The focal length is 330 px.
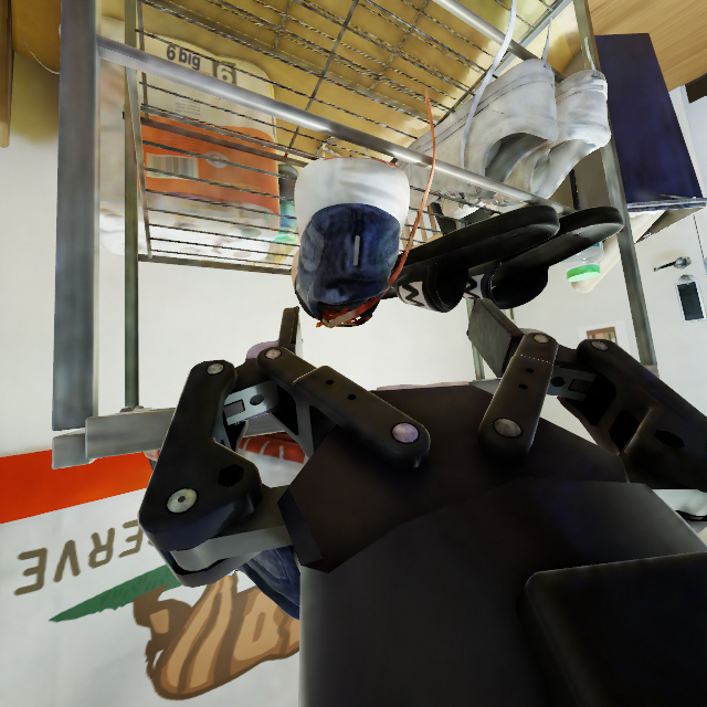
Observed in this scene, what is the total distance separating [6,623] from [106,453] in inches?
32.74

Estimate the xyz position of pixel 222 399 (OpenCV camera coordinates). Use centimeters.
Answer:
(-3.9, 1.4, 10.0)

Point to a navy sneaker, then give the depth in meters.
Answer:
(338, 229), 0.243 meters

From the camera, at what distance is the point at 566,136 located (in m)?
0.434

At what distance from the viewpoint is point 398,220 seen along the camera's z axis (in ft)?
0.872

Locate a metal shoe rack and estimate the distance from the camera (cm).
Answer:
[80,109], 16.2 cm

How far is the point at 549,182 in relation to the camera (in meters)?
0.522

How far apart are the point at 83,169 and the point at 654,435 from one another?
246mm

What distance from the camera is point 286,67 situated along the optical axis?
614mm

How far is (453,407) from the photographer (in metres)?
0.095

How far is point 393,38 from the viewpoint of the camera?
1.898 ft

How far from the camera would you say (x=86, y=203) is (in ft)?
0.519

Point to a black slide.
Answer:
[434, 275]

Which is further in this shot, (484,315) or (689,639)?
(484,315)

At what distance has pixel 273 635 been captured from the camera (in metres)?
0.929

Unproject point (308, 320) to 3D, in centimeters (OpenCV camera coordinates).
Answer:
(-16.0, -11.7, 118.6)

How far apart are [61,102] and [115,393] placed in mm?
771

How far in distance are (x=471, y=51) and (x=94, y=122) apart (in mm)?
721

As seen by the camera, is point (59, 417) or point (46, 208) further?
point (46, 208)
